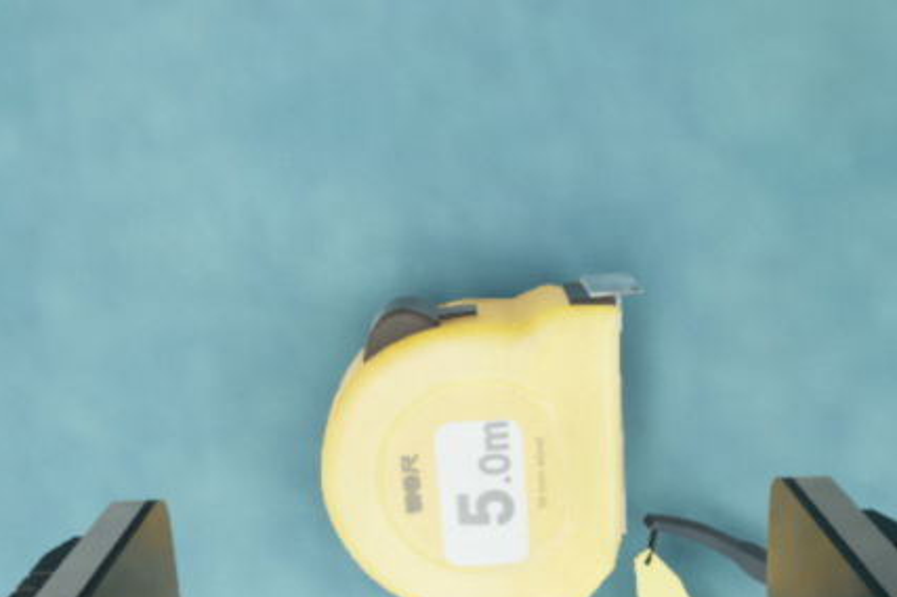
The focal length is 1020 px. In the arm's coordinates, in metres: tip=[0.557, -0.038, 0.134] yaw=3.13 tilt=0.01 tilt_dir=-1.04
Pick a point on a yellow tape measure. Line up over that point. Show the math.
Yellow tape measure: at (425, 444)
Where the gripper would land: (467, 427)
Offset right in the picture ~ -0.008 m
Offset up in the picture ~ -0.003 m
Picture right, in the arm's axes = (cos(yaw), sin(yaw)) = (cos(3.13), sin(3.13)) = (-1.000, 0.012)
Picture up, in the arm's axes = (-sin(yaw), cos(yaw)) = (-0.012, -1.000)
Move = offset right * picture right + offset up * picture up = -0.008 * (-1.000, 0.012) + (-0.003) * (-0.012, -1.000) = (0.008, 0.003) m
Goal = tip + move = (0.557, -0.038) + (0.008, 0.003) = (0.565, -0.035) m
Length of the move = sqrt(0.008**2 + 0.003**2) = 0.009 m
Lined up before the move (within 0.02 m)? 0.009 < 0.02, so yes
